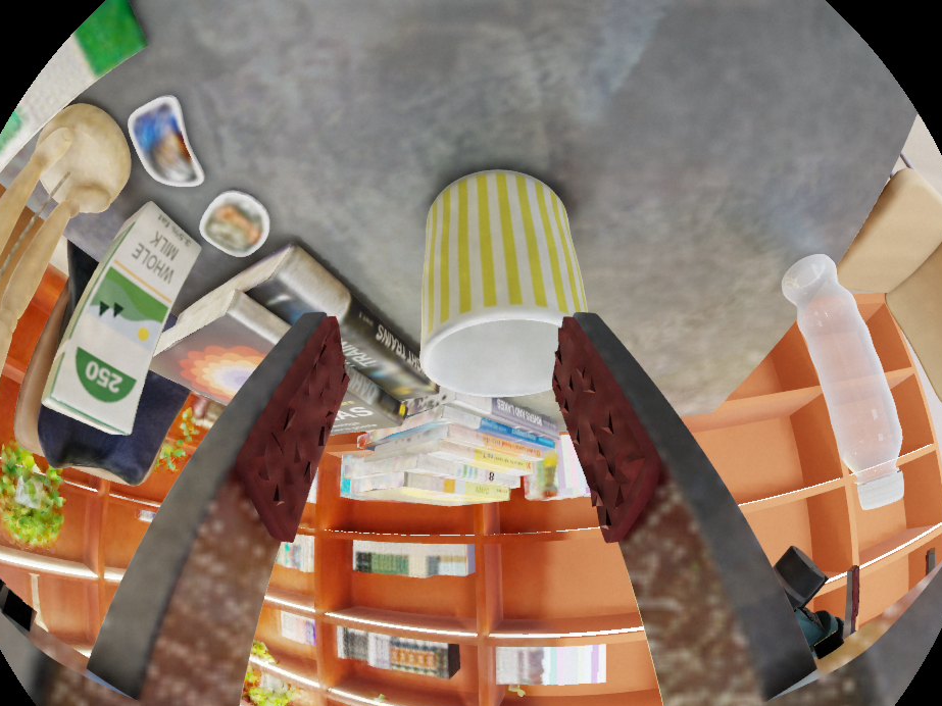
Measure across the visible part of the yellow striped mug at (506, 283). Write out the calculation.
Actual size ≈ 7.1 cm
Edges: (422, 281), (583, 285)
Size in pixels = √((583 - 422)² + (285 - 281)²) = 161 px
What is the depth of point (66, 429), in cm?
37.2
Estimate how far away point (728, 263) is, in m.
0.213
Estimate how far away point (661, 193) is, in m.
0.167
